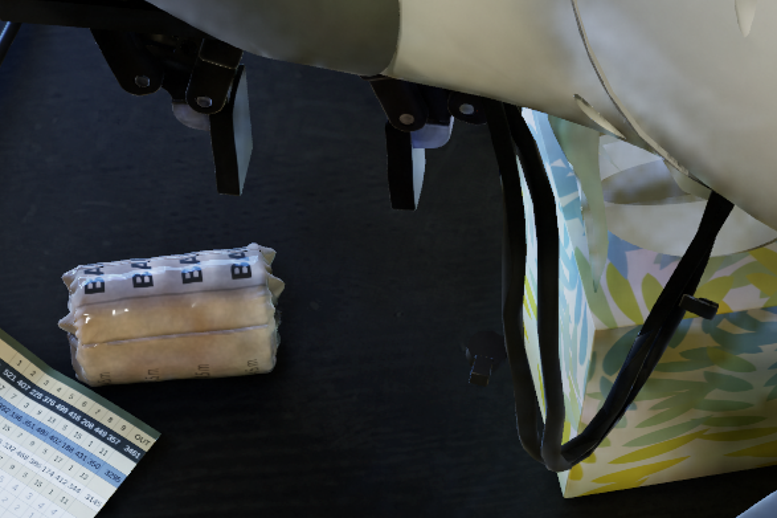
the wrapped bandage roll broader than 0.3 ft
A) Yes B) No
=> B
